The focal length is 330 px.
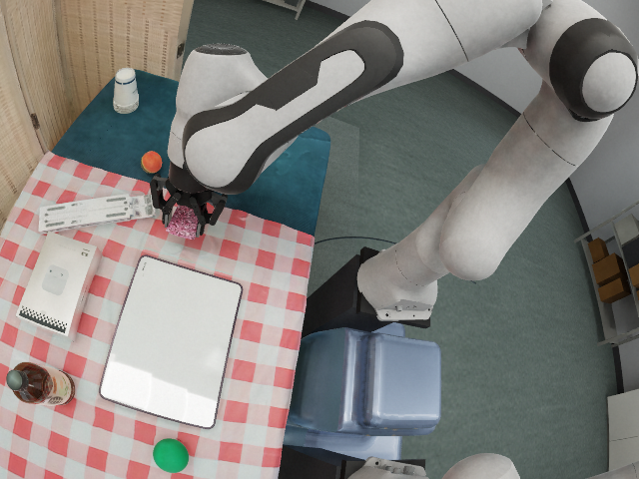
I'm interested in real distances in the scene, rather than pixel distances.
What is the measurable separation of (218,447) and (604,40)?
0.77m

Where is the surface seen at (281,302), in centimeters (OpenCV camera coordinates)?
(-8.0, 13.3, 68.4)

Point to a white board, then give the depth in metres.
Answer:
(169, 350), 0.555 metres

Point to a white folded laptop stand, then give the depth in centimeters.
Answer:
(65, 213), 56.7 centimeters

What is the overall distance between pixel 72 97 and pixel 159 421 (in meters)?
1.16

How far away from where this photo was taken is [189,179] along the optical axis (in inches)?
18.26

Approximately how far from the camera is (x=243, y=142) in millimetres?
302

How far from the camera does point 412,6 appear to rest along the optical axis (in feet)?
0.77

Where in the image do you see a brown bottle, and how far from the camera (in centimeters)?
(48, 388), 33.8 centimeters

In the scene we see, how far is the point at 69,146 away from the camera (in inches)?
25.47

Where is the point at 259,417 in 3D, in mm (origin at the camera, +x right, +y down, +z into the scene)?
(-114, 336, 558)

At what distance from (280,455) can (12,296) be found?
24.32 inches

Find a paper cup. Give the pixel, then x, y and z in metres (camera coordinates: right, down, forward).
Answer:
(127, 77), at (-0.487, -0.411, 0.675)

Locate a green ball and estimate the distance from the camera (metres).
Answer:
[175,455], 0.429 metres

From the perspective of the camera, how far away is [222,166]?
31.5cm

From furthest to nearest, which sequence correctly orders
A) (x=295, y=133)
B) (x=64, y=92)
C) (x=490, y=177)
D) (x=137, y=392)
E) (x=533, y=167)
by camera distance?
(x=64, y=92), (x=137, y=392), (x=490, y=177), (x=533, y=167), (x=295, y=133)

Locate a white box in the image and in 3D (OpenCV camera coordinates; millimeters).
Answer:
(54, 264), at (-504, 48, 491)

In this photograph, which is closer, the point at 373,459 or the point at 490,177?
the point at 490,177

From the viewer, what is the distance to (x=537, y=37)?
24.0cm

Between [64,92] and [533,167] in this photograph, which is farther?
[64,92]

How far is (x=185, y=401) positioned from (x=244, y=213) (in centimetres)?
43.1

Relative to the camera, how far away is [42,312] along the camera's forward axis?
44.6 centimetres

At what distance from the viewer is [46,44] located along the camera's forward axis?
603mm
